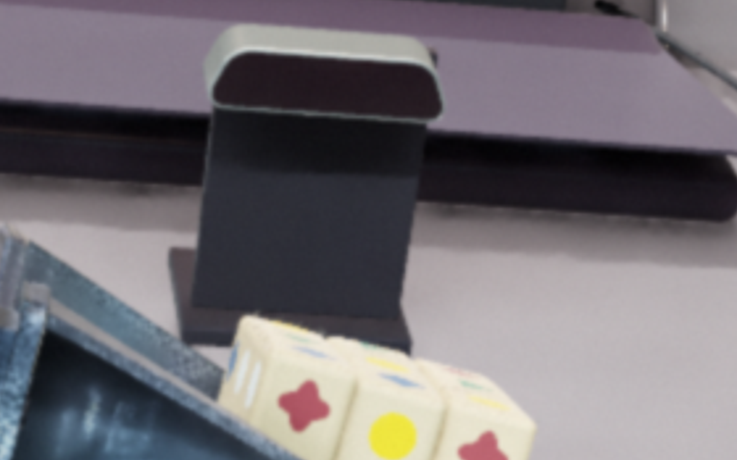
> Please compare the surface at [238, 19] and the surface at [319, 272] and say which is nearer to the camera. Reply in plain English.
The surface at [319, 272], I think.
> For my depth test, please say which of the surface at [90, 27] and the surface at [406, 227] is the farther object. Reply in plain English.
the surface at [90, 27]
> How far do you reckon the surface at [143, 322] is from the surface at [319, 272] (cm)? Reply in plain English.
38.7 centimeters
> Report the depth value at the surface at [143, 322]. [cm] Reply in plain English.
Its depth is about 66.2 centimeters.
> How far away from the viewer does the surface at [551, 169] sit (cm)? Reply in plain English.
Roughly 116.8 centimeters.
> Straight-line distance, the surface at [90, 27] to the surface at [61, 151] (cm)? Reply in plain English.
About 10.1 centimeters.
